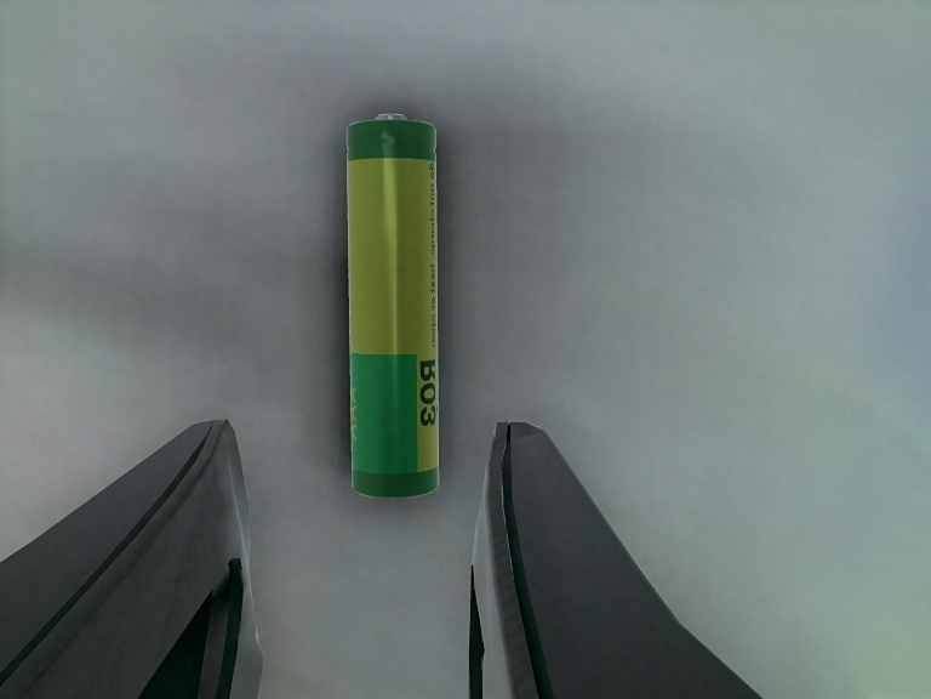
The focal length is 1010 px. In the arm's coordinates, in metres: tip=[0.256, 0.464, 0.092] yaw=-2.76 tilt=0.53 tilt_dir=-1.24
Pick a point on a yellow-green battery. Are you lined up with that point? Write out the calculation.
Yellow-green battery: pixel (410, 426)
Where the gripper would land: (375, 437)
Error right in the image: about 0.004 m
Error up in the image: about 0.001 m
Image right, in the arm's axes = (cos(yaw), sin(yaw)) = (cos(-2.76), sin(-2.76)) = (-0.928, -0.372)
Image up, in the arm's axes = (-sin(yaw), cos(yaw)) = (0.372, -0.928)
Move = error right * image right + error up * image up = 0.004 * (-0.928, -0.372) + 0.001 * (0.372, -0.928) = (-0.003, -0.002) m
Goal = tip + move = (0.256, 0.464) + (-0.003, -0.002) = (0.253, 0.462) m
Length of the move = sqrt((-0.003)^2 + (-0.002)^2) = 0.004 m
Lined up (within 0.02 m)? 0.004 < 0.02, so yes
